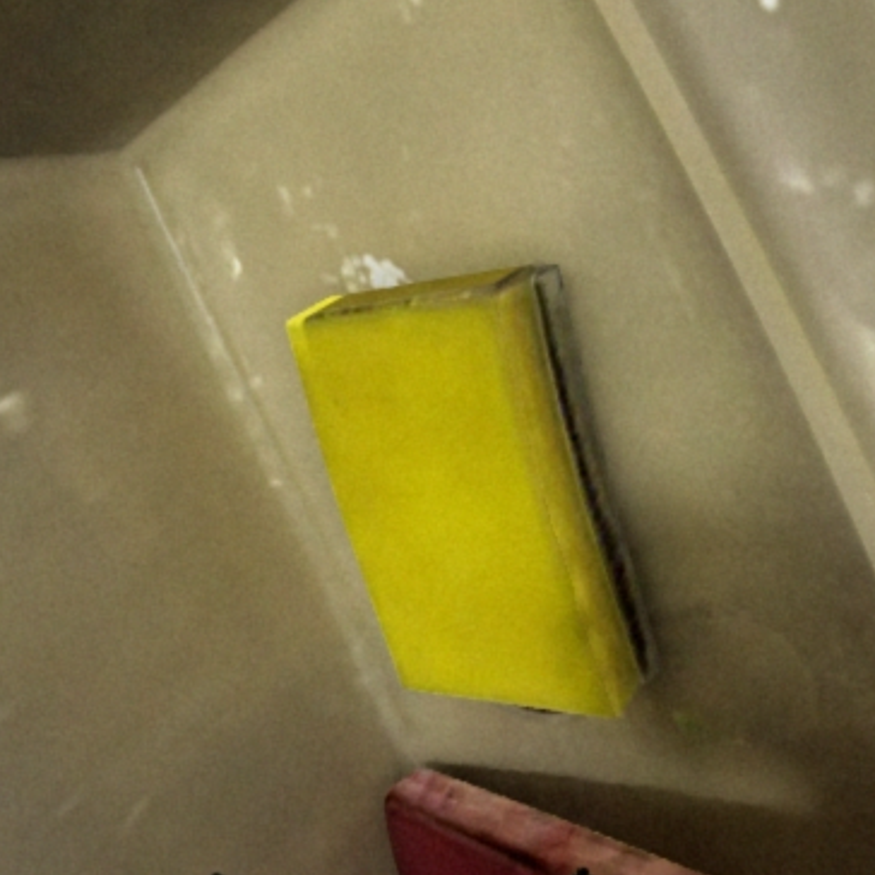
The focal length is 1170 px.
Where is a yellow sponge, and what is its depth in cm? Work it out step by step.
Pixel: (460, 585)
Edge pixels: (418, 281), (528, 706)
Size in pixels = √((528 - 418)² + (706 - 281)²) = 439 px
Actual size ≈ 12.1 cm
Distance = focal length · actual size / size in pixels = 1170 · 12.1 / 439 = 32.2 cm
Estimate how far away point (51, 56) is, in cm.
29.2
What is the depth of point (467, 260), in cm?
31.7
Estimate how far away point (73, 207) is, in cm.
36.3
